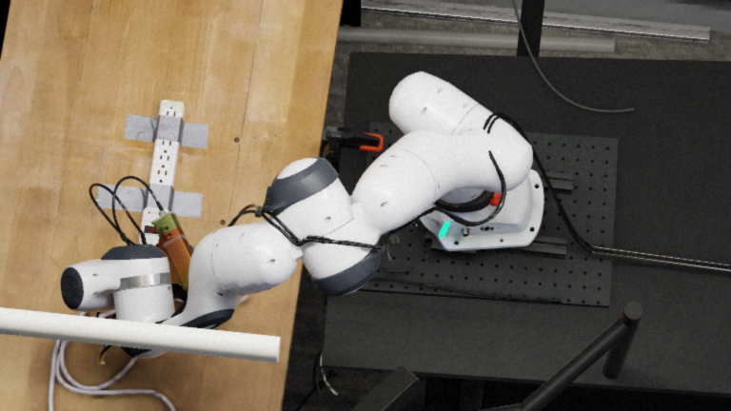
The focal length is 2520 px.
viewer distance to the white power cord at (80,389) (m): 4.38
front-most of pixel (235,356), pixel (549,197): pixel (235,356)
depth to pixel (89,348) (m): 4.41
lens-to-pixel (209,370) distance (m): 4.40
